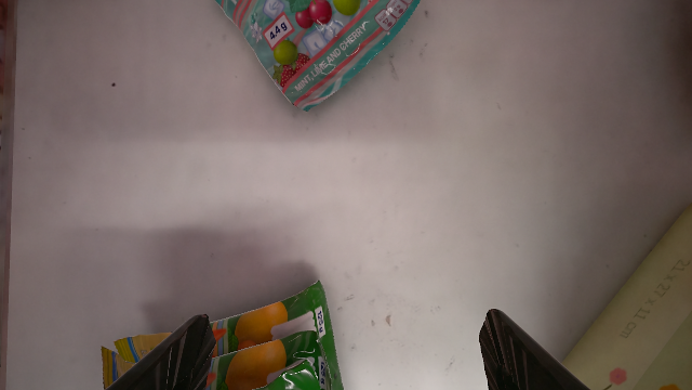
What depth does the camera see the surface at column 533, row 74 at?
Approx. 24.9 cm.
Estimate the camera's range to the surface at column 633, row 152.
Approx. 24.6 cm.
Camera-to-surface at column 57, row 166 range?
Approx. 25.2 cm.
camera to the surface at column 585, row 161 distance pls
Approx. 24.6 cm.
